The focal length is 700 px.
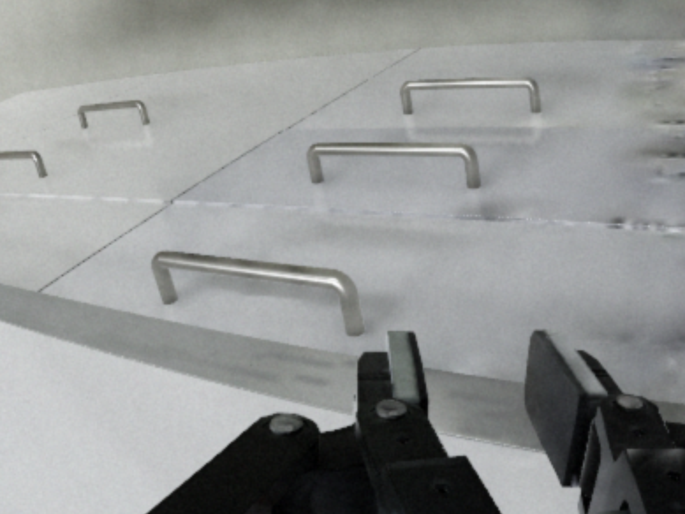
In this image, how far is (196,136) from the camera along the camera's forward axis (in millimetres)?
807

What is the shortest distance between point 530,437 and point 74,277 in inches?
15.30

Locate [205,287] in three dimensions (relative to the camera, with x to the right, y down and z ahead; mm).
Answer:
(-91, 21, 457)

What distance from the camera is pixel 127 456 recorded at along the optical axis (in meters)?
0.395

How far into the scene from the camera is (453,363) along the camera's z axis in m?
0.335

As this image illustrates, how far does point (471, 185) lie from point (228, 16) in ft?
3.165

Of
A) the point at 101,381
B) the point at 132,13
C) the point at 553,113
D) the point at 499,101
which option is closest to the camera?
the point at 101,381

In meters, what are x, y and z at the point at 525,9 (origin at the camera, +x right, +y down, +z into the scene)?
(0.293, -0.389, 1.034)

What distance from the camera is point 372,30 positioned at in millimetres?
1185

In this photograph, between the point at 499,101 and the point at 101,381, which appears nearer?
the point at 101,381

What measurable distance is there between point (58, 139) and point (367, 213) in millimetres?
640

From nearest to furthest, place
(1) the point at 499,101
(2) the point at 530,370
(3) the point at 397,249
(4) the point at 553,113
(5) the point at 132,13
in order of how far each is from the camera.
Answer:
(2) the point at 530,370
(3) the point at 397,249
(4) the point at 553,113
(1) the point at 499,101
(5) the point at 132,13

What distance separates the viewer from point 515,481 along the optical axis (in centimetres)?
24.5

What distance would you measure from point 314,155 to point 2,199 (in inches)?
16.37

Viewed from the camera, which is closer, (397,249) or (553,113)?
(397,249)

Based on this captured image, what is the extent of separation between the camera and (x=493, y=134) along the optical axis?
24.20 inches

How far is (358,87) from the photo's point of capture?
0.879 meters

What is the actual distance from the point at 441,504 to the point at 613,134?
54.0 cm

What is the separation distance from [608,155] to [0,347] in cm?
46.8

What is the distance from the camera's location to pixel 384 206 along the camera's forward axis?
0.515 metres

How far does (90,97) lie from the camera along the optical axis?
1.254 meters

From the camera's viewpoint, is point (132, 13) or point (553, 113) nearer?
point (553, 113)

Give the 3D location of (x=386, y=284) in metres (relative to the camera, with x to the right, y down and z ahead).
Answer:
(0.026, 0.016, 0.417)
